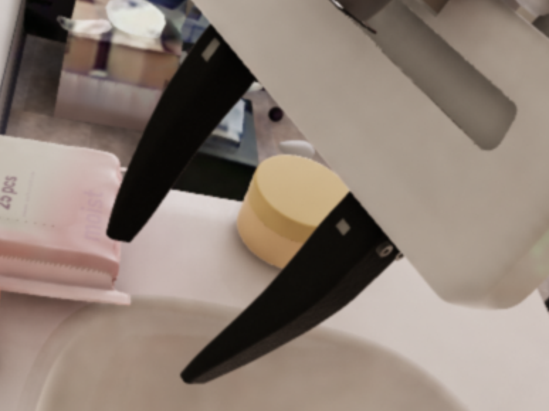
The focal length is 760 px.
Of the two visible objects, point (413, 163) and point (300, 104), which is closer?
point (413, 163)

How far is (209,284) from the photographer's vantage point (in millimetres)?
466

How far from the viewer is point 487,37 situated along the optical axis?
22.4 cm

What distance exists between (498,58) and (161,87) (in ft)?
5.638

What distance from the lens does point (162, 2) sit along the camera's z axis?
168.2 cm

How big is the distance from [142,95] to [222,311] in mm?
1507

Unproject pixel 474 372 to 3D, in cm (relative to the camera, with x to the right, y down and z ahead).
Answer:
(12.9, 10.7, 48.7)

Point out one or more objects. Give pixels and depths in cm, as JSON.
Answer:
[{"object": "yellow jar", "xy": [287, 248], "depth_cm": 48.2}]

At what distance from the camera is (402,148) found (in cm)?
23.5

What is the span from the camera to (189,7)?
6.935 feet

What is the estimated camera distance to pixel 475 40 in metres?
0.226

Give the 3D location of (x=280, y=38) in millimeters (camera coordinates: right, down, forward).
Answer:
(2, -60, 273)

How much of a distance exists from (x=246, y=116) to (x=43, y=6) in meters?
0.687

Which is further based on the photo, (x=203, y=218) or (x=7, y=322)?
(x=203, y=218)

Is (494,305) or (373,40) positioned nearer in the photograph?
(494,305)

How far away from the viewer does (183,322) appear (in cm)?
45.2

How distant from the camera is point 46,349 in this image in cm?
39.6

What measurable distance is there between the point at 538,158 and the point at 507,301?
0.046m
